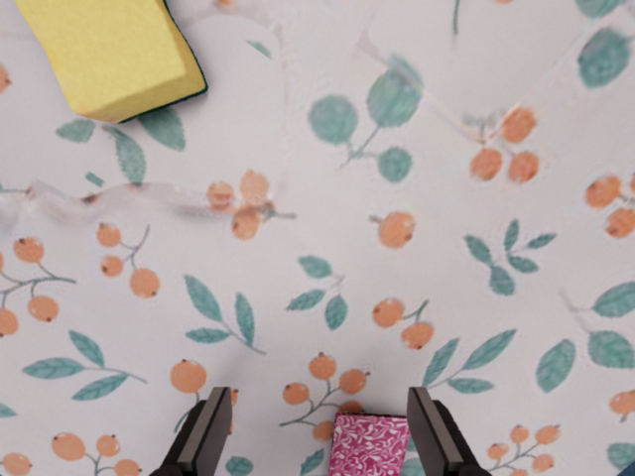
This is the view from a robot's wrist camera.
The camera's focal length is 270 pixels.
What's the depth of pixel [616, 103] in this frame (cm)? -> 17.0 centimetres
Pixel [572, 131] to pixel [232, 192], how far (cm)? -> 22.1 centimetres
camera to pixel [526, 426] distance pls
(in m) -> 0.224 metres
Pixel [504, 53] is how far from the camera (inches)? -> 6.4 inches
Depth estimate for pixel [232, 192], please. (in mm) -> 180 millimetres
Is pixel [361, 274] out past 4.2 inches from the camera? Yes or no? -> yes
